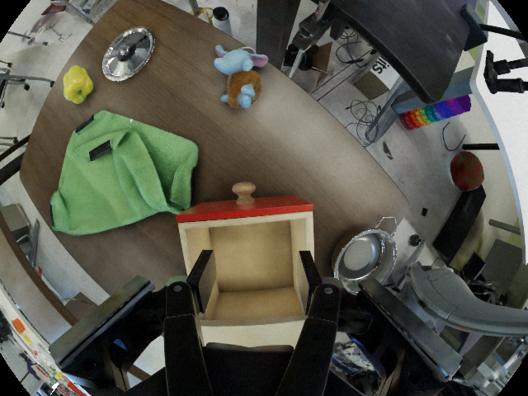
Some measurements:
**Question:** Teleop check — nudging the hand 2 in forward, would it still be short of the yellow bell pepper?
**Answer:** Yes

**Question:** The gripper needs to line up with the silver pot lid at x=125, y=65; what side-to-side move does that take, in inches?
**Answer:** Left by 7.7 in

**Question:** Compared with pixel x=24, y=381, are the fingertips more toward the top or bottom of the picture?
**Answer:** Top

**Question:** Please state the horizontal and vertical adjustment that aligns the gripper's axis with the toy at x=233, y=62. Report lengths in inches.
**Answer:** Left by 1.1 in, up by 6.6 in

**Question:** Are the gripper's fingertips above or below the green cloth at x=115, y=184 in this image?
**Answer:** Below

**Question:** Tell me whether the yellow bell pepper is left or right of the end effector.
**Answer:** Left

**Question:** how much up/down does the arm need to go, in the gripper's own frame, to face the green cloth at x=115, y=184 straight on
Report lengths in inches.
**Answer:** Up by 1.1 in

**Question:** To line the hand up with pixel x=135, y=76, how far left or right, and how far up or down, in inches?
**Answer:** Left by 7.0 in, up by 7.1 in

